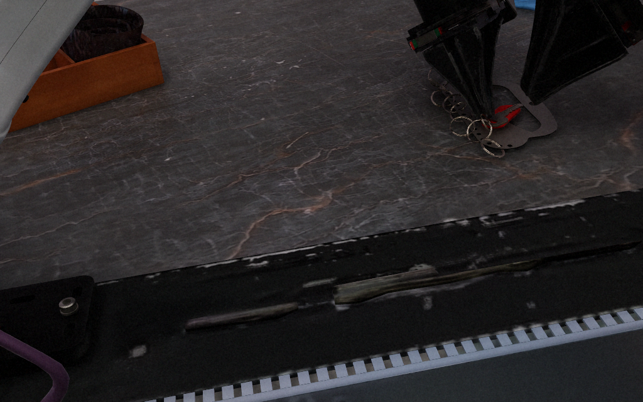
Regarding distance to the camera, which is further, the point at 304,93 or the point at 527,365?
the point at 304,93

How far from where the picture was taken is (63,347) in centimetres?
39.6

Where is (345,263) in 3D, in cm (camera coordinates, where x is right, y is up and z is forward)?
(1.6, -4.3, 46.5)

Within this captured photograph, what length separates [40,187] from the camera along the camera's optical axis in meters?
0.59

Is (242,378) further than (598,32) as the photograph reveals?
No

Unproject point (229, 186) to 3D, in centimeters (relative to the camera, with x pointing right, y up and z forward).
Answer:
(-7.8, 1.2, 56.6)

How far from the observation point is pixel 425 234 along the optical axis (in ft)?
1.59

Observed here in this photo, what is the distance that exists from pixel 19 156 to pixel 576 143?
0.51 m

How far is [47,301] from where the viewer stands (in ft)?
1.42

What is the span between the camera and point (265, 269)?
1.531 ft

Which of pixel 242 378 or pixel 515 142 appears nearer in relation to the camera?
pixel 242 378

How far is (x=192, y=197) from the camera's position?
0.56 metres

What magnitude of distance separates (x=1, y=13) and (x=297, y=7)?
24.57 inches

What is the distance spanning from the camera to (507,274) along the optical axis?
1.450 ft

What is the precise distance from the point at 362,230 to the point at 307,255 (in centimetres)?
5.1

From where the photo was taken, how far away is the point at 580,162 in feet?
1.81

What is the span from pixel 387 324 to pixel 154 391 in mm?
143
